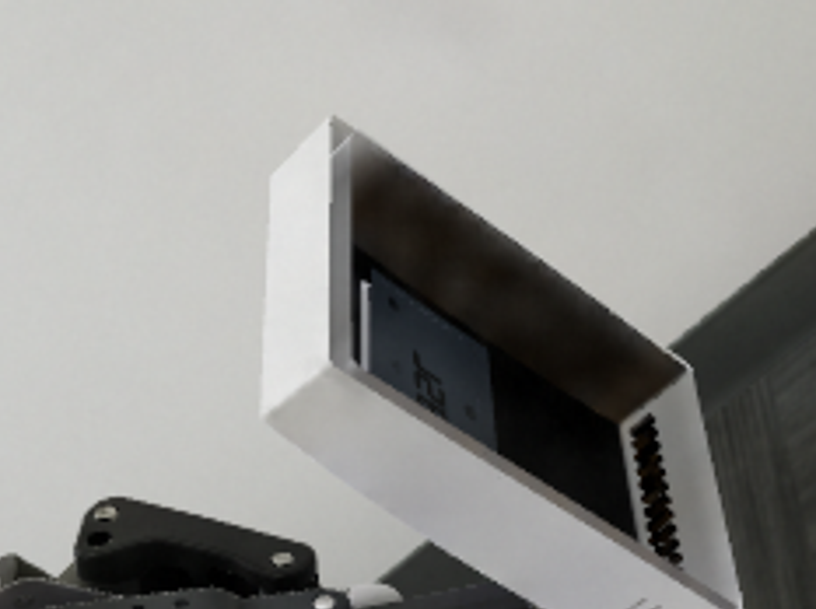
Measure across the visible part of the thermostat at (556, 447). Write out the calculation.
Real span ≈ 12.6 cm
Edge pixels: (270, 248), (735, 573)
Span in the image = sqrt((735 - 270)^2 + (573 - 248)^2) = 567 px
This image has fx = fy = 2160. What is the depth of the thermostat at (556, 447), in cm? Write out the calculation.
Depth = focal length * real span / span in the image = 2160 * 12.6 / 567 = 48.0 cm
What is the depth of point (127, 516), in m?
0.50
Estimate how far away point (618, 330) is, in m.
0.51
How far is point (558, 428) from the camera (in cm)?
50.7
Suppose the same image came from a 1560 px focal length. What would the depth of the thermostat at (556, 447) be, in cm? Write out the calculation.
Depth = focal length * real span / span in the image = 1560 * 12.6 / 567 = 34.7 cm
